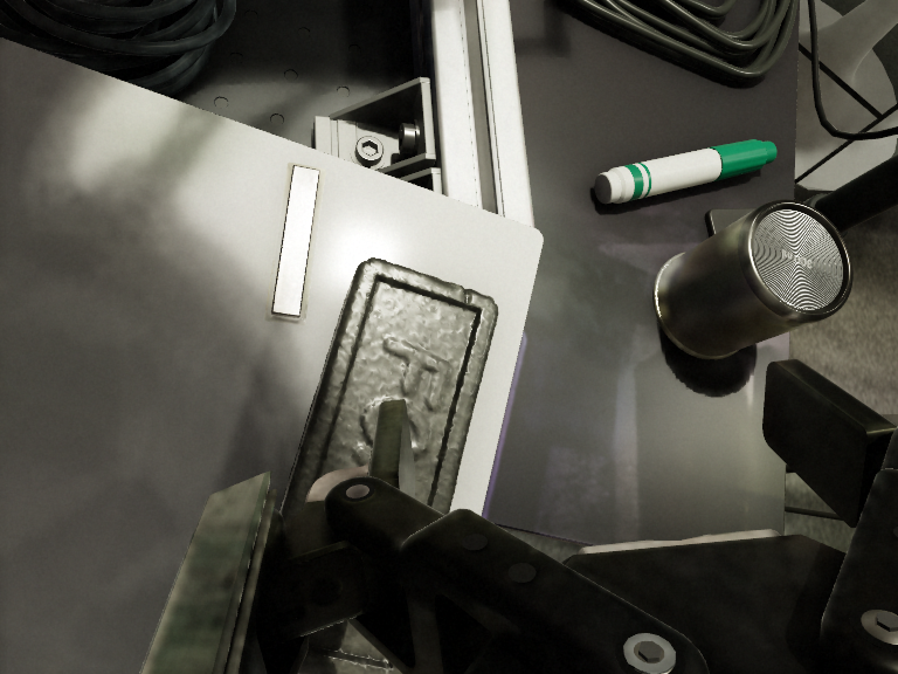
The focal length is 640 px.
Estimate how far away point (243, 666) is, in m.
0.08
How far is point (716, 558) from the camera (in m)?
0.09
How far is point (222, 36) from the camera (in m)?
0.30
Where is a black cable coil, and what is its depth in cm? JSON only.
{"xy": [627, 14], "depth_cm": 36.8}
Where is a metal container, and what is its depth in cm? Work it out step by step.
Location: (760, 284)
Opposite edges: (724, 228), (778, 335)
Size in pixels = sqrt((778 - 724)^2 + (335 - 228)^2) = 120 px
True size ≈ 5.4 cm
Depth = focal length * true size / size in pixels = 640 * 5.4 / 120 = 28.8 cm
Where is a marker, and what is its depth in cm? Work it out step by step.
Location: (656, 178)
Opposite edges: (654, 159), (662, 192)
Size in pixels = sqrt((662 - 654)^2 + (192 - 159)^2) = 34 px
True size ≈ 1.8 cm
Depth = focal length * true size / size in pixels = 640 * 1.8 / 34 = 33.9 cm
